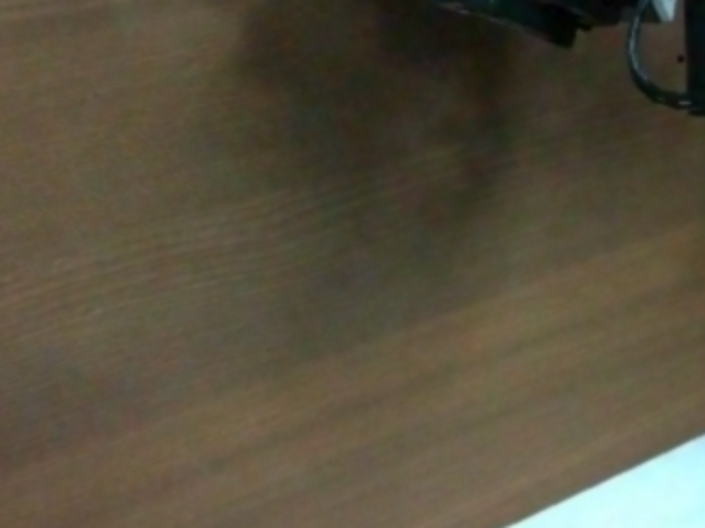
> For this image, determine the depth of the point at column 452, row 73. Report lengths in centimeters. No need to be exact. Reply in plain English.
From the viewpoint of this photo, the point at column 452, row 73 is 60 centimeters away.
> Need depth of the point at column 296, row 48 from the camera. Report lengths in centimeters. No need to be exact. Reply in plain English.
The camera sees the point at column 296, row 48 at a depth of 56 centimeters.
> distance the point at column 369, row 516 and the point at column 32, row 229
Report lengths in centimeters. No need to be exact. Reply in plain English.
The estimated distance from the point at column 32, row 229 to the point at column 369, row 516 is 26 centimeters.
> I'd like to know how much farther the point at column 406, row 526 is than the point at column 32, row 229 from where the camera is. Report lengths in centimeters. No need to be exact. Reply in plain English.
From the viewpoint, the point at column 406, row 526 is farther than the point at column 32, row 229 by approximately 9 centimeters.
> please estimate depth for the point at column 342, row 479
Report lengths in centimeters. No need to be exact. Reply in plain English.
The estimated depth of the point at column 342, row 479 from the camera is 60 centimeters.
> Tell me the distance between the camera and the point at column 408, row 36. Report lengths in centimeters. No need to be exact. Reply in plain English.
The point at column 408, row 36 has a depth from the camera of 59 centimeters.
